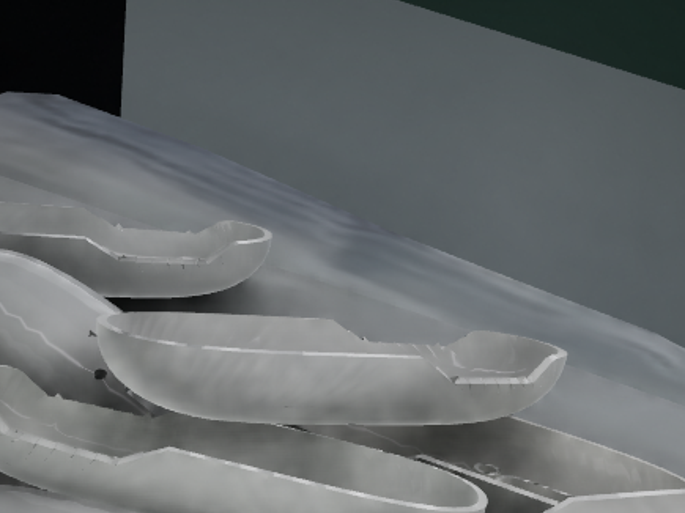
How far is point [243, 184] from the white housing seen at [259, 369], in millimetres? Just the number.

175

How far is point [580, 276] from point [444, 282], in millimetres? Just the number.

1656

How far is point [666, 354] from point [482, 225], in millimetres? Just the number.

1747

How far is point [65, 167] from point [473, 225], in millimetres? Just the number.

1705

Which is nearer in depth, the white housing seen at [259, 369] or point [580, 276]?

white housing seen at [259, 369]

